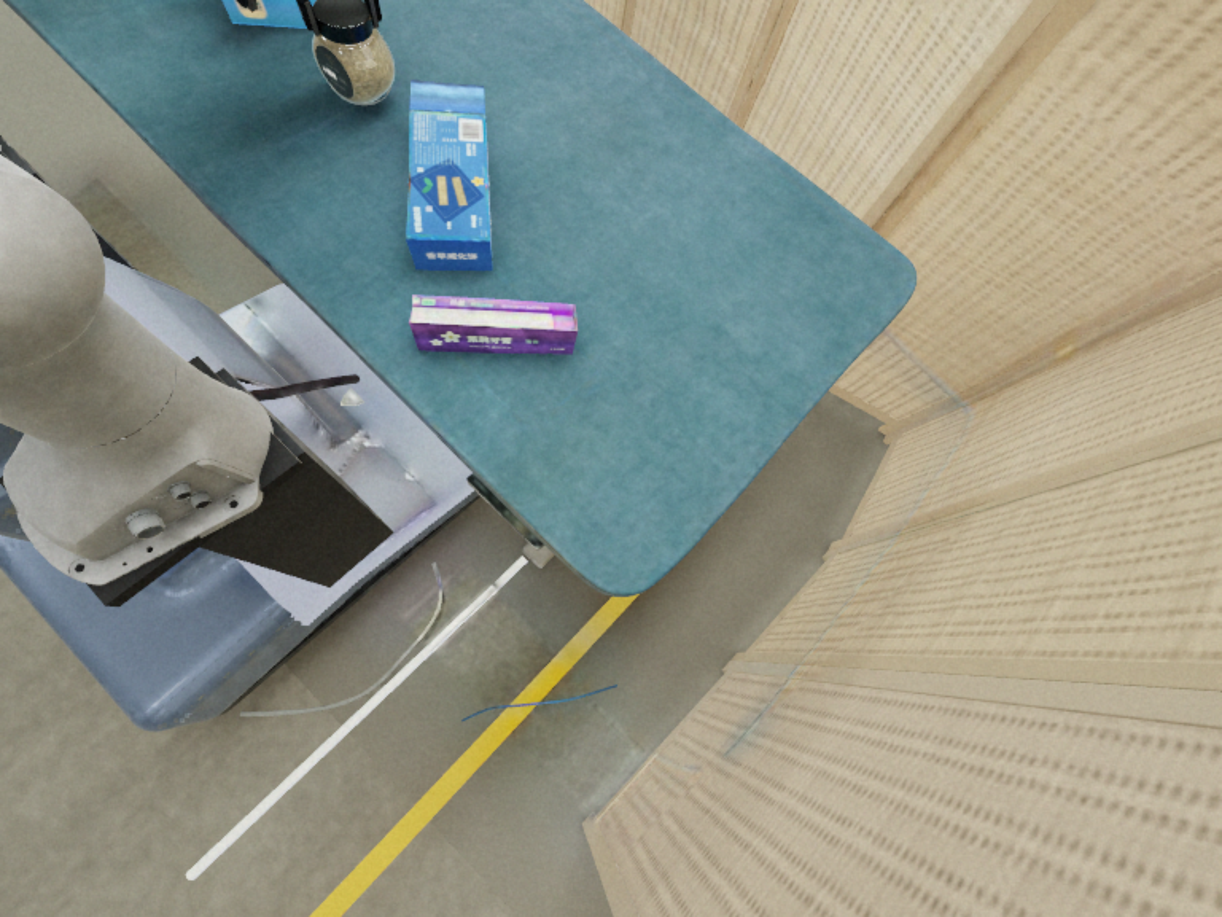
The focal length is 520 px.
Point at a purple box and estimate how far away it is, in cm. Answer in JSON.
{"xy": [449, 317], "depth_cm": 59.1}
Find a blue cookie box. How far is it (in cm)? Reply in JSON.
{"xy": [431, 241], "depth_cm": 62.6}
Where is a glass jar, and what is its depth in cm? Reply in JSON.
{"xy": [354, 83], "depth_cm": 68.1}
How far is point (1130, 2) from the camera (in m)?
0.716
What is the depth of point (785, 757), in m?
0.783
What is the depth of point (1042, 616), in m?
0.618
